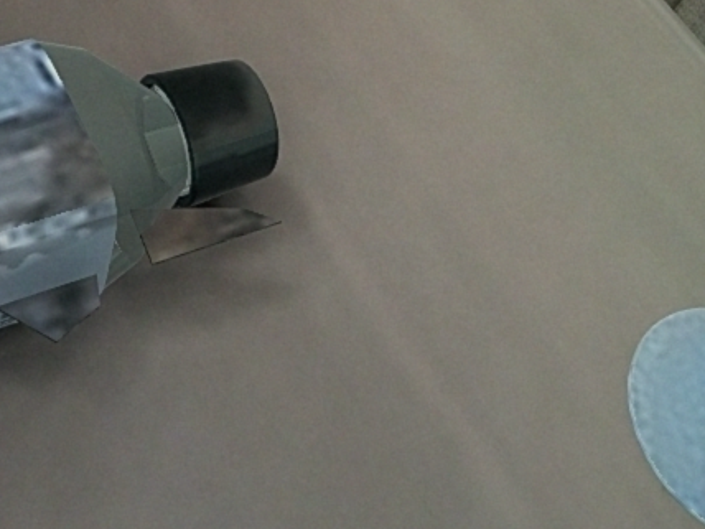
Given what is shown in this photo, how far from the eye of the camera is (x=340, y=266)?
30.2cm

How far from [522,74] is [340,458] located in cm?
15.8

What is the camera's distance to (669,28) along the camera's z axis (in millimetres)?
396

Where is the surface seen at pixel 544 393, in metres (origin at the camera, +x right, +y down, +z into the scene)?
(0.055, 0.037, 0.302)

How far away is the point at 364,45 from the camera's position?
1.134 feet

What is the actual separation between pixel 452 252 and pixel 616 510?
0.086m

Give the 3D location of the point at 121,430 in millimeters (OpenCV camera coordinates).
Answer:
(-58, 41, 260)

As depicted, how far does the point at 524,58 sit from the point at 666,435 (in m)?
0.139

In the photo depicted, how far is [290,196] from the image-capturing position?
308 mm

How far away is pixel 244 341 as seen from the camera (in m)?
0.281

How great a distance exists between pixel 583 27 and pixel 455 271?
12.5cm

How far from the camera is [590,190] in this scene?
0.344 m

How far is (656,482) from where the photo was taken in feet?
0.981

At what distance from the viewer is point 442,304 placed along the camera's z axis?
306 mm

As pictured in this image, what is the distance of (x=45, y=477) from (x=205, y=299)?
0.063 m

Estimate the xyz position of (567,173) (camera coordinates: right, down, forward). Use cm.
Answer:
(7.1, -3.0, 34.5)

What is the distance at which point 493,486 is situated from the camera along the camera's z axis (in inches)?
11.14

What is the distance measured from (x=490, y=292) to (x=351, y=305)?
0.045 meters
